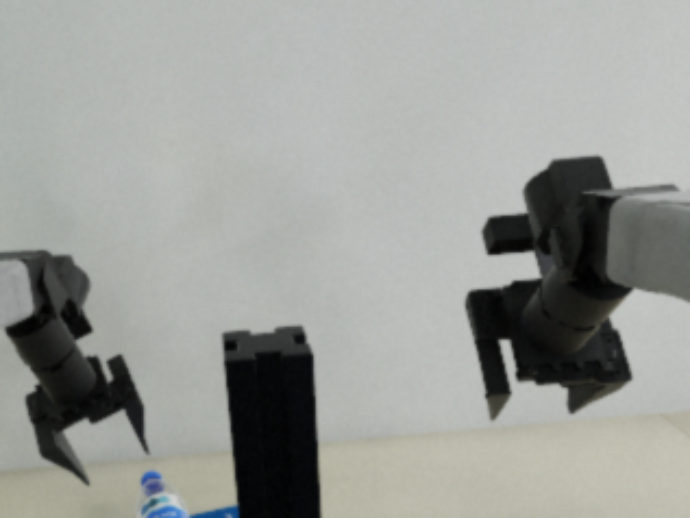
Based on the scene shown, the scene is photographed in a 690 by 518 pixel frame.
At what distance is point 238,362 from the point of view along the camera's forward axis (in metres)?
0.250

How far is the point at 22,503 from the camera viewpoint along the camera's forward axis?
1006 millimetres

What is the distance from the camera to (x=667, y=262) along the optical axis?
48.2cm

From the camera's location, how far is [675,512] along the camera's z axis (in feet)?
3.255

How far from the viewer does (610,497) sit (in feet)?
3.366

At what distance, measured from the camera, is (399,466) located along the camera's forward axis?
1105 mm

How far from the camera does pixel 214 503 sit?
1.008 m

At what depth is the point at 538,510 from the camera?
0.996 metres

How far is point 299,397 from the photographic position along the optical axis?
0.844 ft
